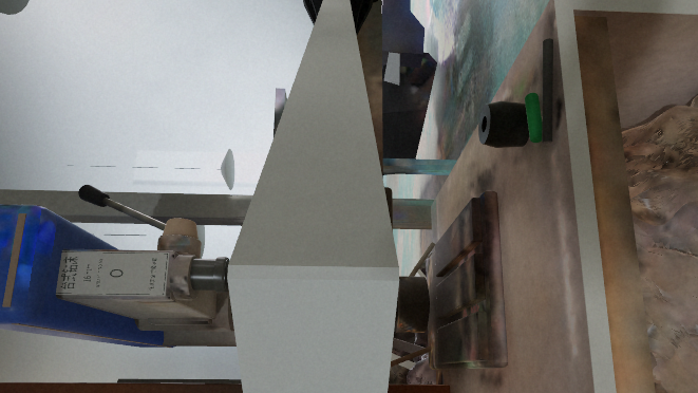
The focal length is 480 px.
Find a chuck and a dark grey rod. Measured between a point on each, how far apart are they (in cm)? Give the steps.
Chuck: pixel (498, 132), depth ≈ 52.5 cm
Dark grey rod: pixel (549, 129), depth ≈ 46.9 cm
Offset across the image ≈ 3.6 cm
Depth offset = 52.5 − 46.9 = 5.6 cm
Total distance = √(offset across the image² + depth offset²) = √(3.6² + 5.6²) = 6.7 cm
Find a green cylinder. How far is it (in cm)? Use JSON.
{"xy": [532, 99], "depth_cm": 49.9}
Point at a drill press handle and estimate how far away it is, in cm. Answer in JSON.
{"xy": [86, 192], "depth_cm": 76.1}
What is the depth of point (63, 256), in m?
0.630
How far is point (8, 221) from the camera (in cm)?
58.5
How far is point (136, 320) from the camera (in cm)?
86.3
